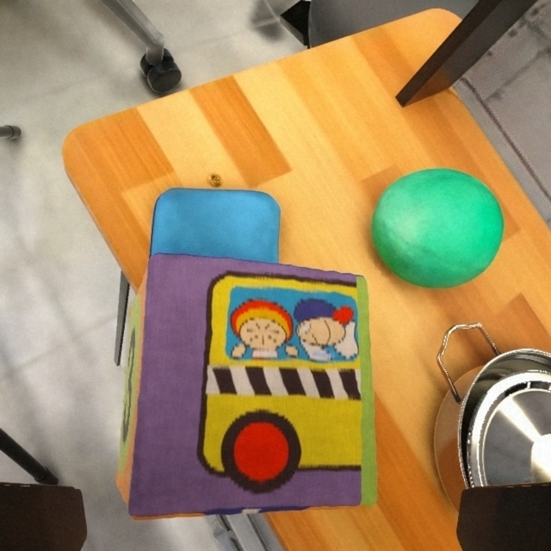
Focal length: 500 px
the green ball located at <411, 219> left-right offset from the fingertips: Right 6.3 centimeters
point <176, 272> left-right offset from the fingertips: Left 3.0 centimeters
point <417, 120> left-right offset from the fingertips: Right 9.2 centimeters
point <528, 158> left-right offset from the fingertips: Right 16.1 centimeters
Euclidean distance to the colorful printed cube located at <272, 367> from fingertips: 5.8 centimeters
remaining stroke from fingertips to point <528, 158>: 24.2 centimeters
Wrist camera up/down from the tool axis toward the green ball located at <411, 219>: Up
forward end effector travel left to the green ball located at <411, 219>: 14.6 centimeters
